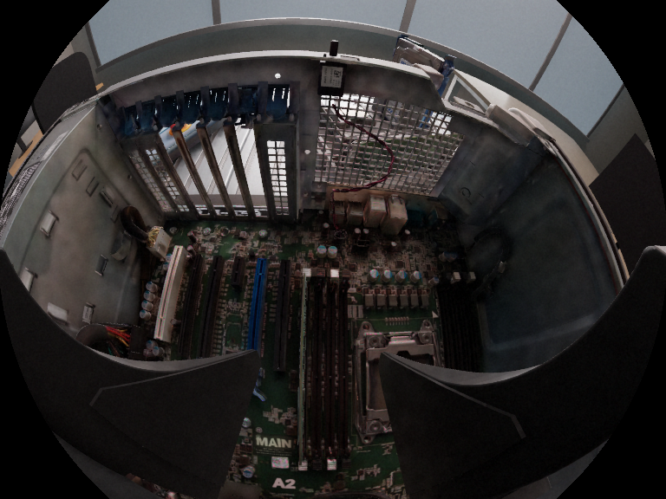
Question: Identify whichever of the spot at (491, 179) and the green ram module located at (300, 399) lies farther from the camera.
Answer: The spot at (491, 179).

Question: What's the camera depth reading for the spot at (263, 294), in mm? Say it as you would aloud.
Answer: One hundred seventy-six millimetres.

Question: Report the depth value at the spot at (240, 487). Use mm. Say it as you would aloud.
Answer: One hundred one millimetres.

Question: What's the distance to the spot at (377, 468) from the camera position, in mm? Say it as you would aloud.
Answer: One hundred twenty-three millimetres.

Question: Say the depth of the spot at (312, 125). Use mm. Say it as you would aloud.
Answer: One hundred forty-four millimetres.

Question: How far is the spot at (514, 170) from where the picture was taken, in mm? Say it as you would aloud.
Answer: One hundred thirty-two millimetres.

